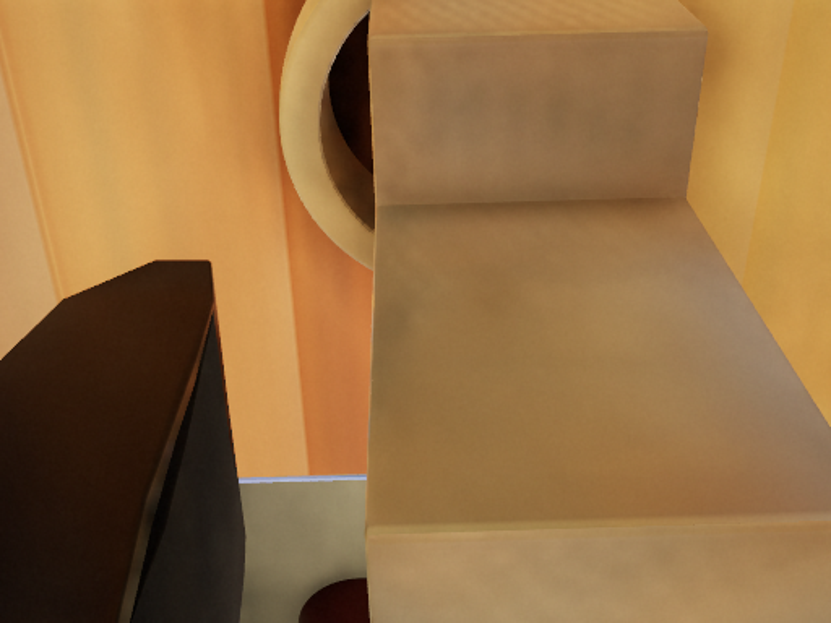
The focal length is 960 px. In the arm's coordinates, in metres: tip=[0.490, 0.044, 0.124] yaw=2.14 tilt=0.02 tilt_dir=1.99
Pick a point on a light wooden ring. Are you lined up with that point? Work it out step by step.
Light wooden ring: at (341, 219)
Where the gripper would land: (535, 230)
Error right in the picture ~ -0.021 m
Error up in the picture ~ 0.002 m
Picture right, in the arm's axes = (cos(yaw), sin(yaw)) = (cos(2.14), sin(2.14)) = (-0.539, 0.842)
Picture up, in the arm's axes = (-sin(yaw), cos(yaw)) = (-0.842, -0.539)
Move = error right * picture right + error up * picture up = -0.021 * (-0.539, 0.842) + 0.002 * (-0.842, -0.539) = (0.010, -0.019) m
New position = tip + move = (0.490, 0.044) + (0.010, -0.019) = (0.500, 0.025) m
Length of the move = sqrt(0.010**2 + (-0.019)**2) = 0.021 m
Lined up (within 0.02 m)? 0.021 >= 0.02, so no
